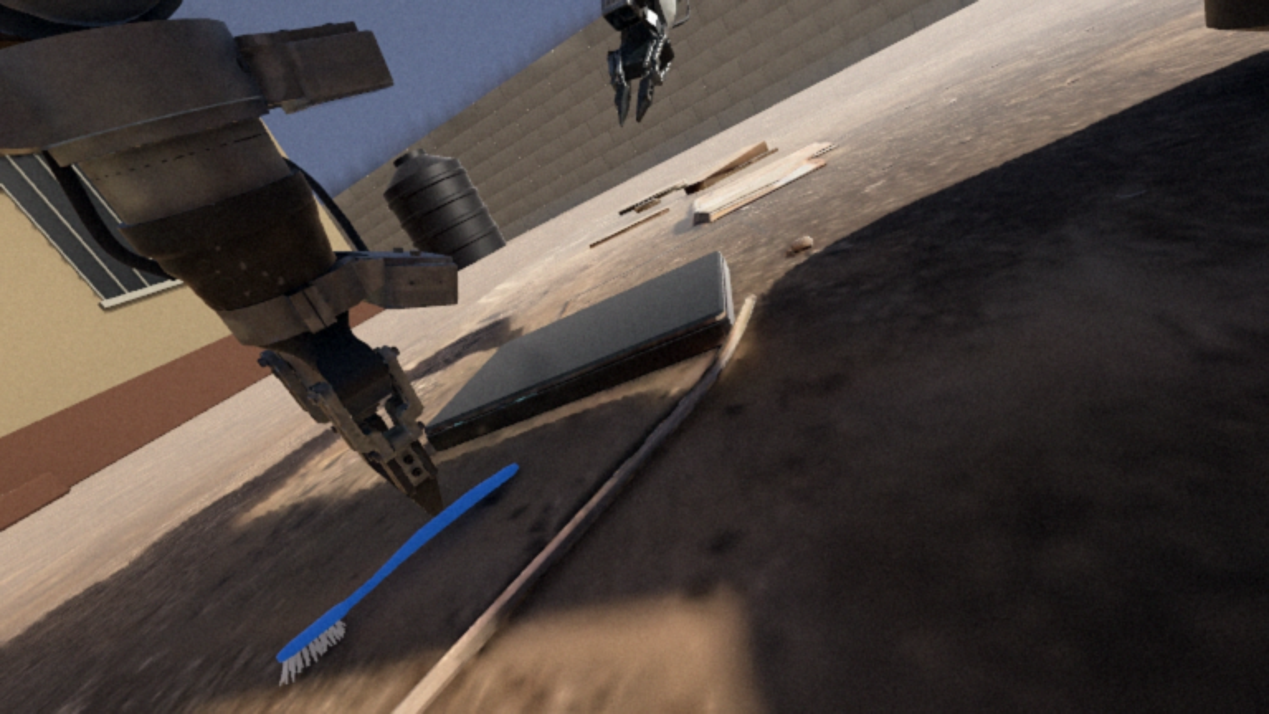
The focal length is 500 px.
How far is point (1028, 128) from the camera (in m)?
0.53
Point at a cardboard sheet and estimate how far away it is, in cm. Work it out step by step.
Pixel: (790, 177)
Edge pixels: (710, 217), (824, 159)
Apparent size = sqrt((824 - 710)**2 + (217 - 159)**2) = 128 px
Actual size ~ 24.1 cm
Depth = focal length * actual size / apparent size = 500 * 24.1 / 128 = 94.1 cm
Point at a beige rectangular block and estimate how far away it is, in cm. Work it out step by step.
Pixel: (716, 176)
Edge pixels: (685, 192), (766, 142)
Apparent size = sqrt((766 - 685)**2 + (192 - 142)**2) = 95 px
Actual size ~ 28.2 cm
Depth = focal length * actual size / apparent size = 500 * 28.2 / 95 = 148.4 cm
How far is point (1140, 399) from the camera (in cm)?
18.2
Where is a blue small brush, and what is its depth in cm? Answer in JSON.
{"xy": [303, 642], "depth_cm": 27.0}
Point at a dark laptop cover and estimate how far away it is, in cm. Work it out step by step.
Pixel: (646, 303)
Edge pixels: (449, 400), (723, 283)
Apparent size = sqrt((723 - 449)**2 + (400 - 283)**2) = 298 px
Actual size ~ 30.8 cm
Depth = focal length * actual size / apparent size = 500 * 30.8 / 298 = 51.7 cm
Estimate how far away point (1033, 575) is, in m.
0.15
